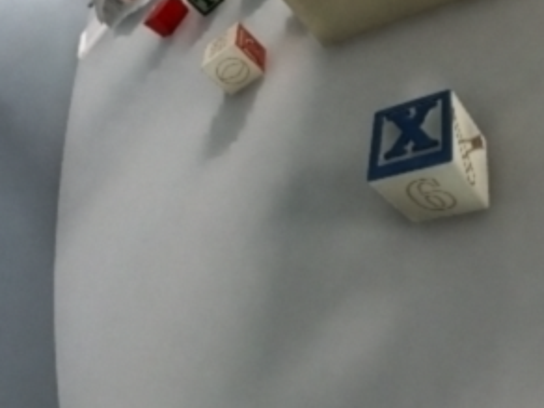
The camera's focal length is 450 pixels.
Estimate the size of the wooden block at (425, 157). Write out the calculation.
Physical span ≈ 4.1 cm
Endpoints: (414, 99), (437, 217)
Span in the image = √((437 - 414)² + (217 - 99)²) = 120 px
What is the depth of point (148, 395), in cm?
20.0
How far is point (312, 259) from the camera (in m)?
0.18
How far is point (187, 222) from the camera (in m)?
0.25
